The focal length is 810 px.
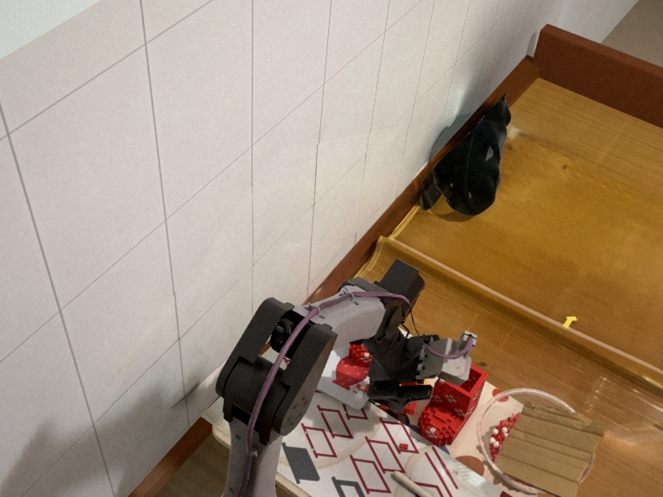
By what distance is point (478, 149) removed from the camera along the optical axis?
2.18 m

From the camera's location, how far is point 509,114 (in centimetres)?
231.6

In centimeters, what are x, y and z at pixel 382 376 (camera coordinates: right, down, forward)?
(7.7, 19.2, 121.5)

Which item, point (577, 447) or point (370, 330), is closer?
point (370, 330)

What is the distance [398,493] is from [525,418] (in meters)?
0.23

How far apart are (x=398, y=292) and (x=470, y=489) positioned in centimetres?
34.2

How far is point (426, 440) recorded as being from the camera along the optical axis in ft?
4.26

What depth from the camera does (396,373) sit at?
120.2cm

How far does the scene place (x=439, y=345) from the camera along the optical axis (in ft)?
3.90

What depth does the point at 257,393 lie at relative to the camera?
0.88 m

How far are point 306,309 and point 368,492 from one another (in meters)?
0.43

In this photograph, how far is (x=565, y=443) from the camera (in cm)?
124.4

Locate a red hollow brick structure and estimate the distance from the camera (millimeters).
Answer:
[448,412], 1285 millimeters

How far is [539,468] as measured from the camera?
121.4 cm

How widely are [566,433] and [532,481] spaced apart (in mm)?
104

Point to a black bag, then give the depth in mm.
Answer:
(473, 193), 2086 mm

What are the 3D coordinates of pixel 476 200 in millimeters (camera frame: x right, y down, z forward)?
(369, -122, 2075)

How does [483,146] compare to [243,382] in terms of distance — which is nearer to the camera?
[243,382]

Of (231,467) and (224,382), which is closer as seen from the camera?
(224,382)
